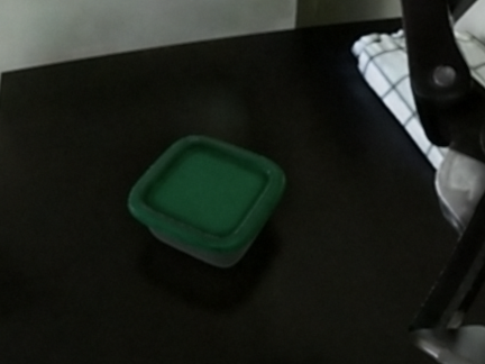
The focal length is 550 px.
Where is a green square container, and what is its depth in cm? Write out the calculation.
Pixel: (191, 184)
Endpoints: (178, 249), (230, 145)
Apparent size = √((230 − 178)² + (249 − 145)²) = 116 px
Physical size ≈ 8.4 cm
Depth = focal length × physical size / apparent size = 550 × 8.4 / 116 = 39.8 cm
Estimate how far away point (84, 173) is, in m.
0.437
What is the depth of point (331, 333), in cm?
31.6
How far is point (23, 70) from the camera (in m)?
0.556
